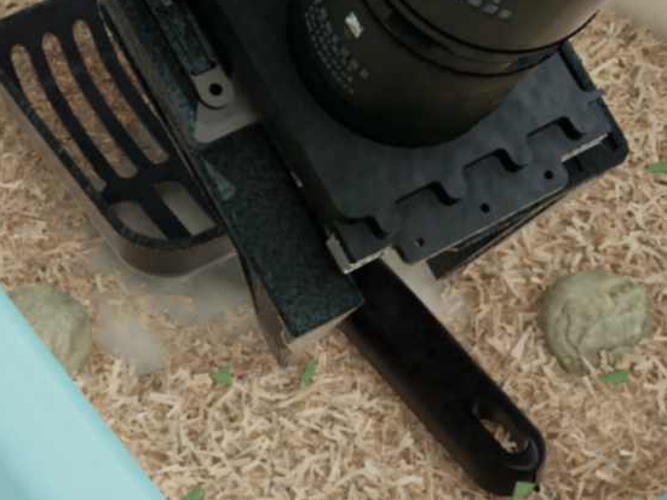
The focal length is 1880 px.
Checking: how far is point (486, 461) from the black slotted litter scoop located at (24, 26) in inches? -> 8.4
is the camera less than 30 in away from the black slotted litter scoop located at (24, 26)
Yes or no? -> Yes
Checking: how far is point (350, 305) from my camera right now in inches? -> 18.1
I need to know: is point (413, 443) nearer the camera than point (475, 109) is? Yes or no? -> No
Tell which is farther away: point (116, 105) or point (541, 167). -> point (116, 105)
